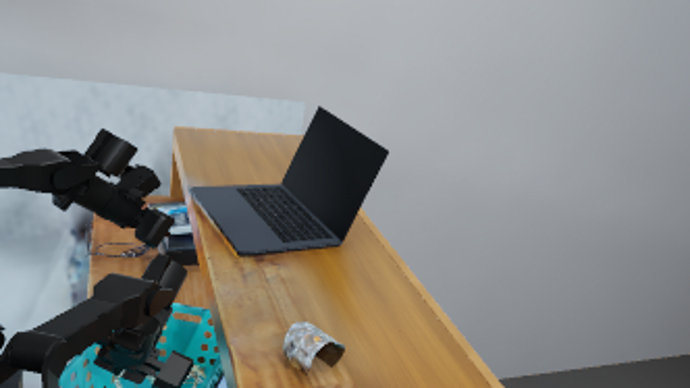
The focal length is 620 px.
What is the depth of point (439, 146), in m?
2.314
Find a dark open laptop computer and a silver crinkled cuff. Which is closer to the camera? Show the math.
Dark open laptop computer: pixel (339, 175), depth ~ 134.0 cm
Silver crinkled cuff: pixel (300, 343), depth ~ 87.9 cm
Comparison: 87.9 < 134.0
Answer: silver crinkled cuff
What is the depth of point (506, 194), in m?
2.536
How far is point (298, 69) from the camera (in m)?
1.982
